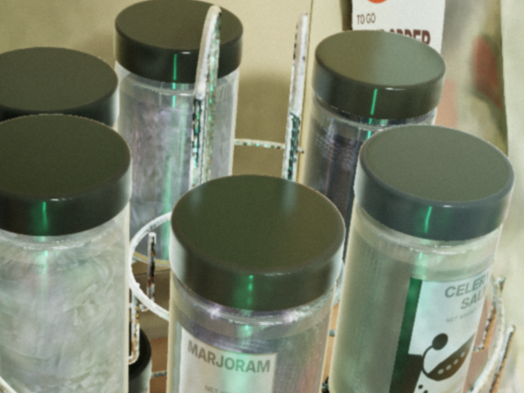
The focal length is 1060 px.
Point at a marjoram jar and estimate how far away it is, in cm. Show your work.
Location: (263, 370)
Opposite edges: (168, 318), (330, 326)
Size in pixels = √((330 - 168)² + (326 - 318)²) = 162 px
Actual size ≈ 4.2 cm
Distance from the camera = focal length · actual size / size in pixels = 1060 · 4.2 / 162 = 27.5 cm
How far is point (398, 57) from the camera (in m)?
0.36
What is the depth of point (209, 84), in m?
0.35
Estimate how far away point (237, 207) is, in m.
0.27
